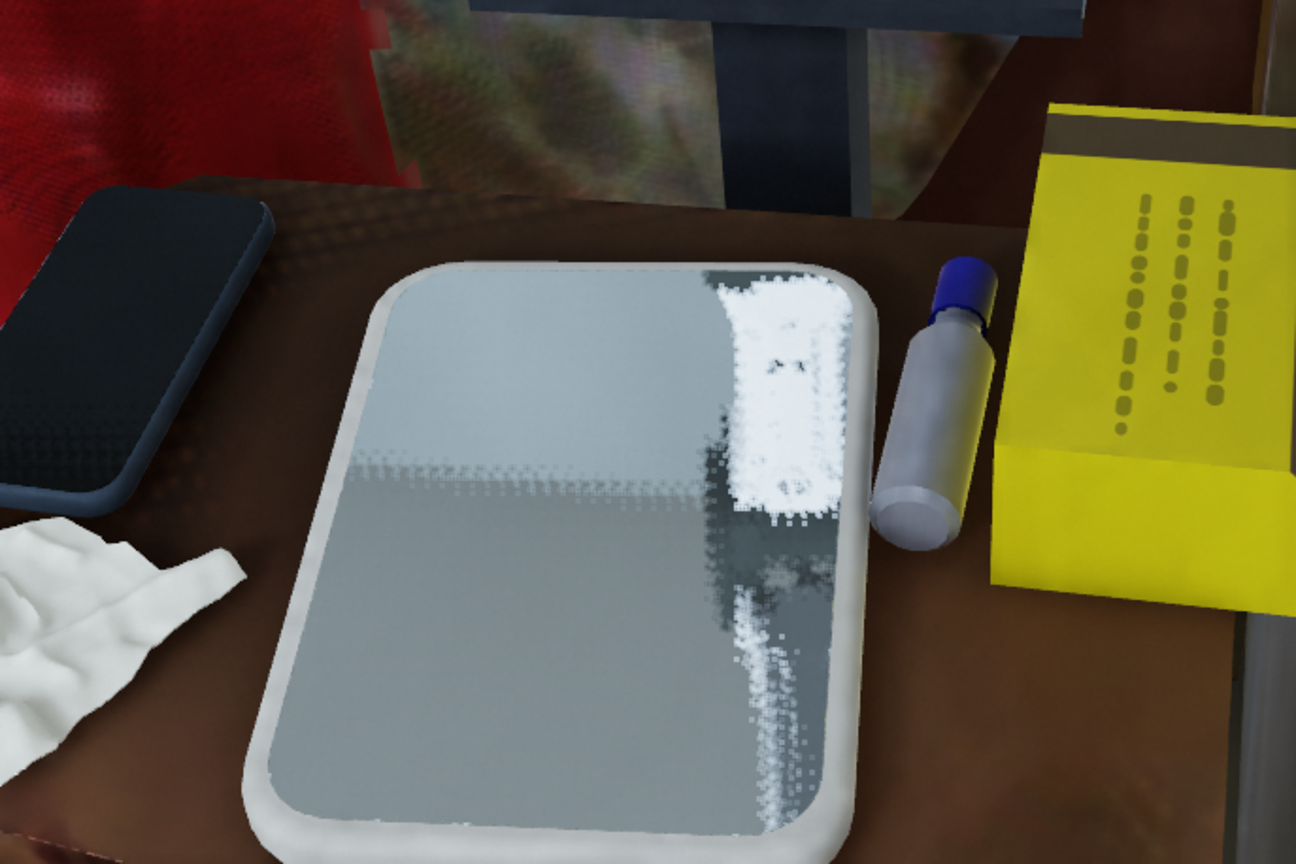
Side to side, the width of the small bottle at x=923, y=438 is about 25 millimetres.
As the crow flies, the small bottle at x=923, y=438 to the black phone at x=116, y=357 is 256 millimetres.
The z-distance from the camera to the black phone at x=116, y=357 is 749 millimetres.
